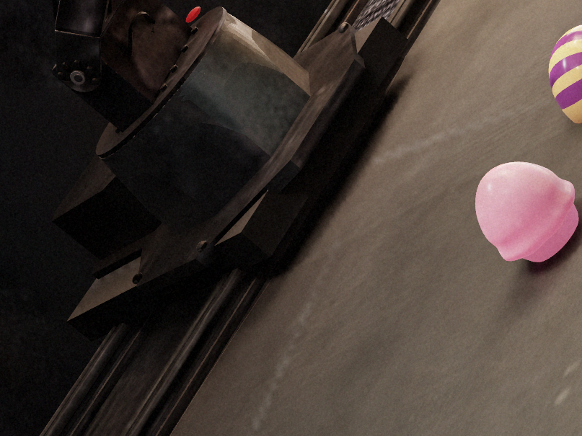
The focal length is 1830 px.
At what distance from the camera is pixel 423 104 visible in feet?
3.59

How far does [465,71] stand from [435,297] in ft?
0.81

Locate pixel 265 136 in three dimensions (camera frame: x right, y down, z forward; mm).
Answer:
(-16, -50, 1120)

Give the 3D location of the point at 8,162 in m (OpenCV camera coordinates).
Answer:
(-0.212, -0.042, 1.377)

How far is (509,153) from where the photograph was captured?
912 mm

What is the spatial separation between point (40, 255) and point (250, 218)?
13.48 inches

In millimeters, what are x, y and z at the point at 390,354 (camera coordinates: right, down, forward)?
(46, 64, 854)

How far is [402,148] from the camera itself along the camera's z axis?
3.499 feet

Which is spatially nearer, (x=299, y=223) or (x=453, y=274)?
(x=453, y=274)

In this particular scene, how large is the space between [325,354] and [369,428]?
0.12 meters

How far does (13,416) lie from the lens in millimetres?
1292

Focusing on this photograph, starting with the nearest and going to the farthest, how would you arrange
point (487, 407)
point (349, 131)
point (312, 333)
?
point (487, 407)
point (312, 333)
point (349, 131)

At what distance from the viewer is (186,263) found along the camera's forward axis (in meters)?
1.11

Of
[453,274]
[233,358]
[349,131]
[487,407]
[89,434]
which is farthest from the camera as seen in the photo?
[89,434]

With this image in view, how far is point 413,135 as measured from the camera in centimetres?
106.8

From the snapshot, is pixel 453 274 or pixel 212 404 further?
pixel 212 404

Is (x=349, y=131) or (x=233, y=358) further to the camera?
(x=349, y=131)

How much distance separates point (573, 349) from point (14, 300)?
71.4 centimetres

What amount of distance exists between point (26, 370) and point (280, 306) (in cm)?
33.3

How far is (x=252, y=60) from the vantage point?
1.13 meters

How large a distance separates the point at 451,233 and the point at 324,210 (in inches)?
8.54

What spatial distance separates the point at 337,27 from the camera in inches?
55.35

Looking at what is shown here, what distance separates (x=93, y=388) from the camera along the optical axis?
1.23 meters
